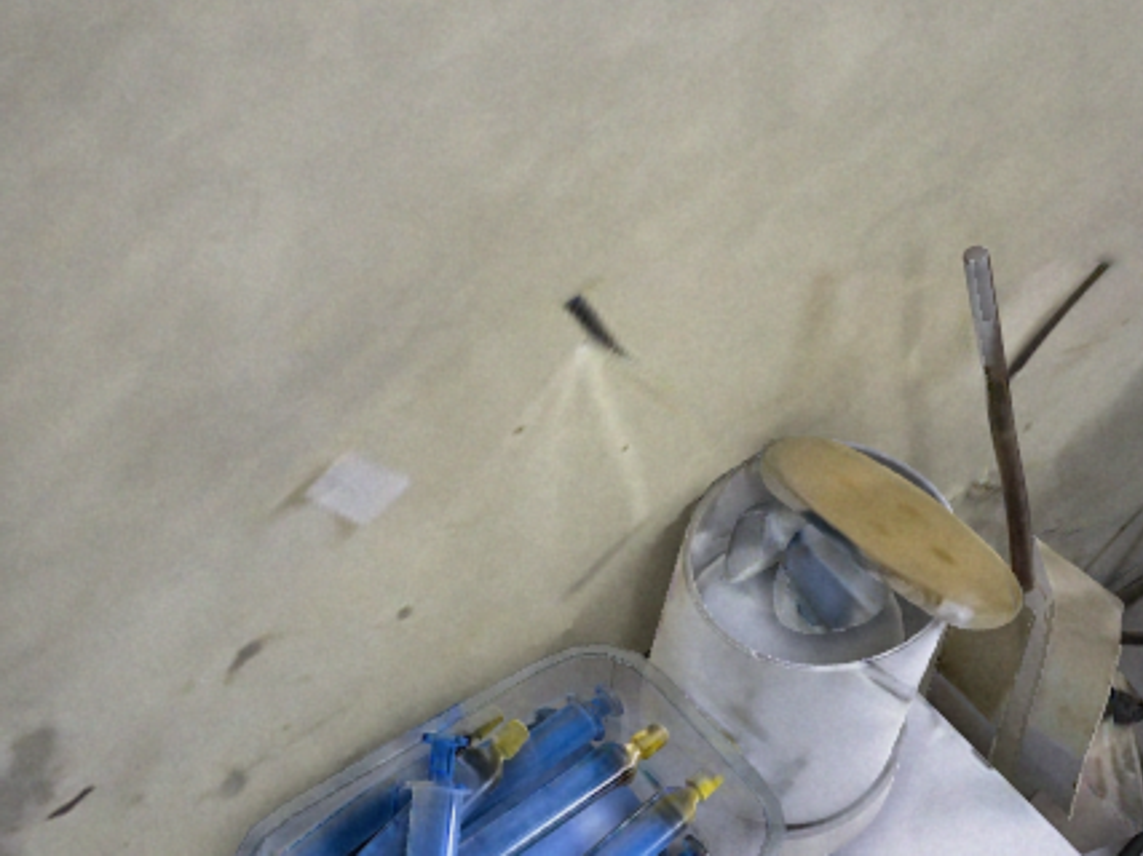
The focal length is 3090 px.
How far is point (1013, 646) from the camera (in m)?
1.11
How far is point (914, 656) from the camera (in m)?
1.01
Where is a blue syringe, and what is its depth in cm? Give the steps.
Position in the image: (434, 809)
Endpoints: (412, 794), (470, 794)
Size in pixels = 470 - 412 = 58 px
True size ≈ 1.9 cm
Distance = focal length · true size / size in pixels = 3090 · 1.9 / 58 = 101.2 cm
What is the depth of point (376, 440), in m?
0.88
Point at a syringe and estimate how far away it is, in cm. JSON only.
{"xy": [638, 830], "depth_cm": 100.1}
